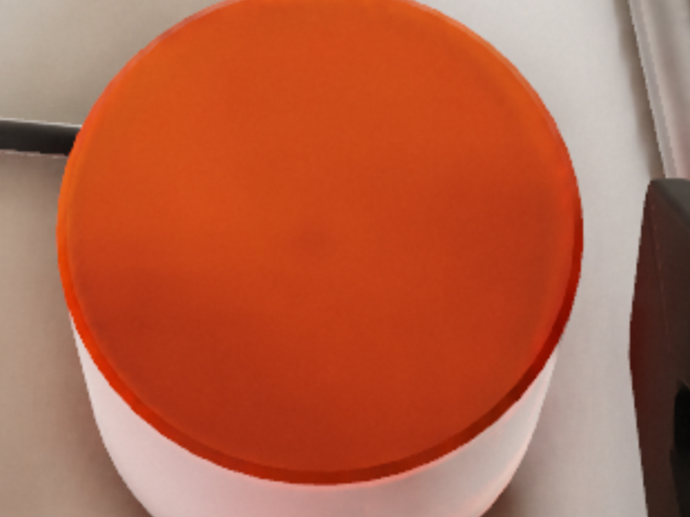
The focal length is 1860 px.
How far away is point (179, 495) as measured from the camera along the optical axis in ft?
0.42

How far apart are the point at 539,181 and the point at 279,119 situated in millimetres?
17

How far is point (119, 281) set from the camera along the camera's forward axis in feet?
0.38

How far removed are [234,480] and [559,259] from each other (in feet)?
0.08

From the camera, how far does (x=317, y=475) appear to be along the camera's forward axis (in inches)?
4.38

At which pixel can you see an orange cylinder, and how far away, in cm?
(281, 353), 11.3 cm

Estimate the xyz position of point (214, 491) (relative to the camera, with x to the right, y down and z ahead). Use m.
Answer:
(-0.008, 0.015, 0.119)

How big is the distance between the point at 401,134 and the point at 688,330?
0.02 m

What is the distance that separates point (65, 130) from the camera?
5.90 inches

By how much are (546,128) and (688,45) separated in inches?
1.44

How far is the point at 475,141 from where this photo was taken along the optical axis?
11.8cm

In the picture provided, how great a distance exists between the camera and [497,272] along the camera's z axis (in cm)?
11.5

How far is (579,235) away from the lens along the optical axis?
0.12m

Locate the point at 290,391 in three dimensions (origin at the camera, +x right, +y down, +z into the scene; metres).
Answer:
(-0.003, 0.008, 0.113)

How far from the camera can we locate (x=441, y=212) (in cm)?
11.6
